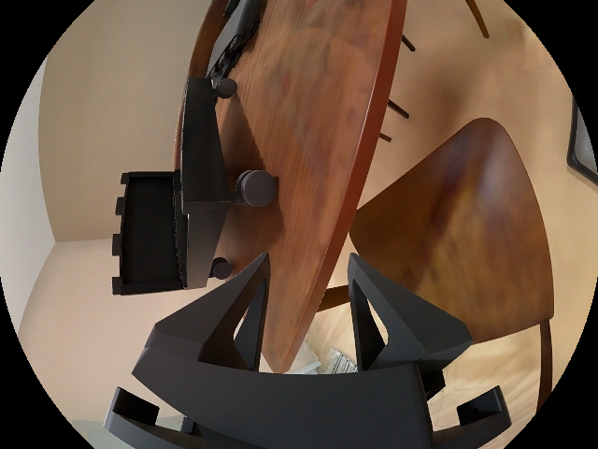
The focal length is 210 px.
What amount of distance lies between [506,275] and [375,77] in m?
0.383

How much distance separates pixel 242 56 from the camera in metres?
0.389

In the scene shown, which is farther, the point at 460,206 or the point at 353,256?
the point at 460,206

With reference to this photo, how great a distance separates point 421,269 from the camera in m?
0.383

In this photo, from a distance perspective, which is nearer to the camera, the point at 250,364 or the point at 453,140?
the point at 250,364

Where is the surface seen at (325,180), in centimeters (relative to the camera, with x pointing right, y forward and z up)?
(2.5, 19.2, 4.2)

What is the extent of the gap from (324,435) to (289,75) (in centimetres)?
31.6

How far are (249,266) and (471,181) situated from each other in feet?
1.319

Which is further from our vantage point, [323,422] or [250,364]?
[250,364]

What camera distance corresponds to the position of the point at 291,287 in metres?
0.252

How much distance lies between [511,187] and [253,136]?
46.0 centimetres

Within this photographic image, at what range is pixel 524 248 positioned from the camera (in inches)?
7.99

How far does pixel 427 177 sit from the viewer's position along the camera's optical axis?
0.362 meters

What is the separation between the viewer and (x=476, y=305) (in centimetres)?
27.7

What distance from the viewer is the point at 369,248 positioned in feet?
1.637

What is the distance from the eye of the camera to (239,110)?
0.386 m

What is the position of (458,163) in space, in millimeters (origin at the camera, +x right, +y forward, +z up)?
(301, 303, 116)
